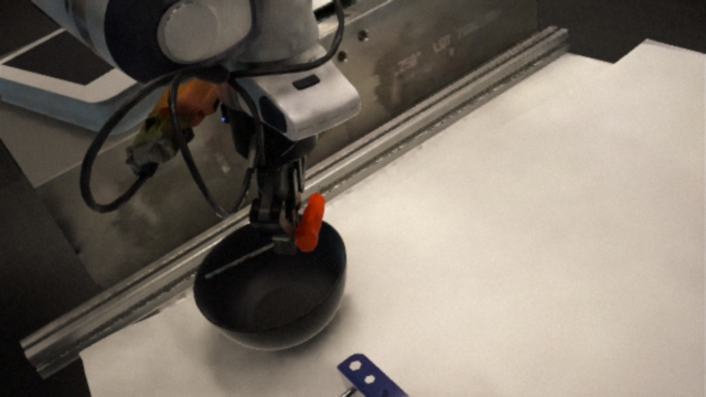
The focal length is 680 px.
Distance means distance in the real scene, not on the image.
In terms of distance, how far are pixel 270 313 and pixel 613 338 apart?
0.364 m

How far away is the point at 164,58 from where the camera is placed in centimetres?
43.0

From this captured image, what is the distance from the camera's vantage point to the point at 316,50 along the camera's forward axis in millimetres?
534

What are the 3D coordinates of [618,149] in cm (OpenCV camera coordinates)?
(33.6, -6.2, 86.1)

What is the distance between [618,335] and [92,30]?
52.0 cm

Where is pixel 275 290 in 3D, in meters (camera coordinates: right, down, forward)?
(-0.092, 0.109, 0.802)

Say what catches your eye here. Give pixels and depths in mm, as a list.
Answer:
- blue metal rack (381, 386): 560 mm

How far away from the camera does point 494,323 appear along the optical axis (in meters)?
0.687

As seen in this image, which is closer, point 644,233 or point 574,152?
point 644,233

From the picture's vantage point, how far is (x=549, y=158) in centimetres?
88.1

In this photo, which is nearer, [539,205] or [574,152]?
[539,205]

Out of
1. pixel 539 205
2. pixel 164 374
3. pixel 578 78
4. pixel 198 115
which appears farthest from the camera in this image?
pixel 578 78

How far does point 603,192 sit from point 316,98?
445 mm

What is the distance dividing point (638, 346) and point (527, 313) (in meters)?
0.107

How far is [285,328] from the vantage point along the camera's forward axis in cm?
67.0

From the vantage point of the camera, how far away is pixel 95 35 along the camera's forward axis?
0.432 meters

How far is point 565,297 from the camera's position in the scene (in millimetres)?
691

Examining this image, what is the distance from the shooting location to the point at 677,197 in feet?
2.509
